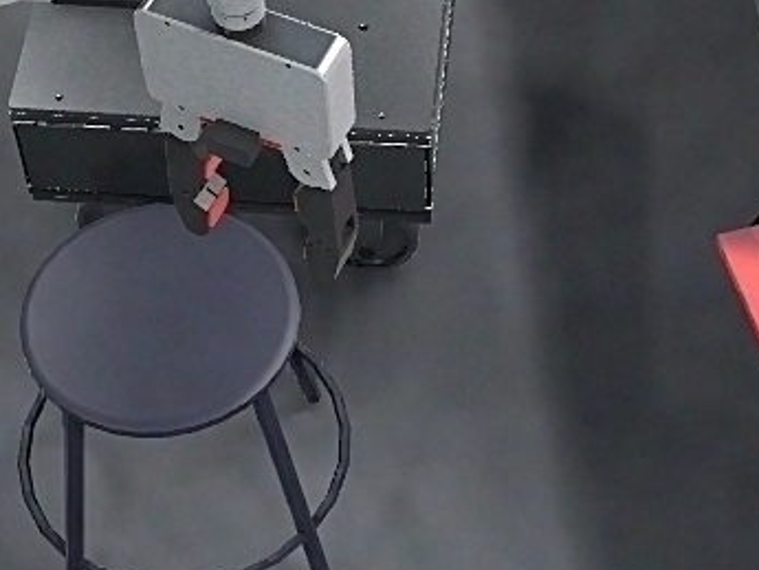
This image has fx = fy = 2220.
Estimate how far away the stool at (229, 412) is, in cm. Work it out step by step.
Real span ≈ 39.2 cm
Opposite edges: (22, 437), (342, 399)
Span in the image = √((342 − 22)² + (437 − 399)²) = 322 px
Depth = focal length × real span ÷ span in the image = 2220 × 39.2 ÷ 322 = 270.3 cm
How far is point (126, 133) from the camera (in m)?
2.73
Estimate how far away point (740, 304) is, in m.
3.06
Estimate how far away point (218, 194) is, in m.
2.02
